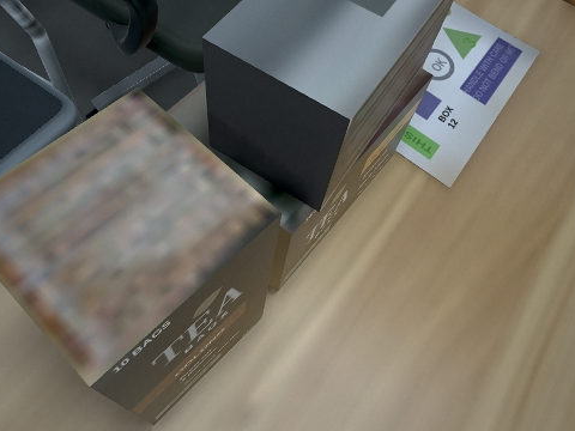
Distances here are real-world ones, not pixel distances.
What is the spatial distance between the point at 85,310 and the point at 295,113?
11.4 centimetres

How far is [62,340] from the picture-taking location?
0.539 feet

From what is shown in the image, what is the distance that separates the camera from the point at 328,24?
0.716ft

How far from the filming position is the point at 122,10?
36.12 inches

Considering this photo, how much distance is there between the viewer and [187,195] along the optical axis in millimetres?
195

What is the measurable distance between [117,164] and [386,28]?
0.131 m

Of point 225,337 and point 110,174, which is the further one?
point 225,337

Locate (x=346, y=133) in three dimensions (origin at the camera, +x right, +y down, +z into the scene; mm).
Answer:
(24, -34, 204)

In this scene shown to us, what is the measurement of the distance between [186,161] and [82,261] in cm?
5.7

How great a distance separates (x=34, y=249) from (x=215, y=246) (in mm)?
66

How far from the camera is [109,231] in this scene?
184mm

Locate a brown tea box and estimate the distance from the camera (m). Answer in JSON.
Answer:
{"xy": [88, 260], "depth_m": 0.178}

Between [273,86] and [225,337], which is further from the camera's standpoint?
[225,337]

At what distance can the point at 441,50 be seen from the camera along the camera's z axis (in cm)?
45.8

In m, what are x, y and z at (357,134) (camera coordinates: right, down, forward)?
(0.033, -0.038, 0.232)

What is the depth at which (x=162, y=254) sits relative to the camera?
182mm

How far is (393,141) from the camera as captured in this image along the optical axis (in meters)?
0.353

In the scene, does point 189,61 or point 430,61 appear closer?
point 430,61
